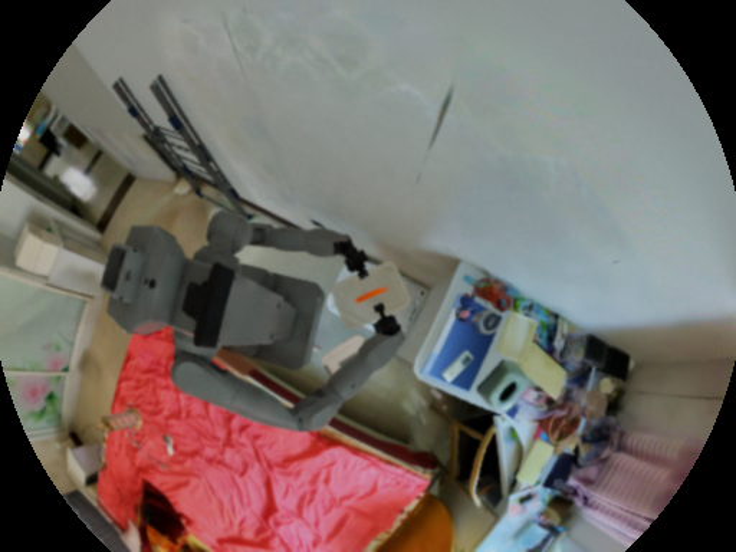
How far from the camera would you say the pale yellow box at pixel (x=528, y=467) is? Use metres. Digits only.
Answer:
0.68
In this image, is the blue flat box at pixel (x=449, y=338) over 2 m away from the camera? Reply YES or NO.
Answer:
NO
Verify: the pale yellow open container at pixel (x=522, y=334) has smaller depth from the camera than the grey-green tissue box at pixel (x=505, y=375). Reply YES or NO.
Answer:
NO
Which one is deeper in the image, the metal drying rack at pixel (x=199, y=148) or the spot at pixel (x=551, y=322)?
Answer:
metal drying rack at pixel (x=199, y=148)
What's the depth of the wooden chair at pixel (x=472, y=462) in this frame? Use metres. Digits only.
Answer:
1.02
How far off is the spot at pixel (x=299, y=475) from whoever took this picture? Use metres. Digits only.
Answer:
0.94
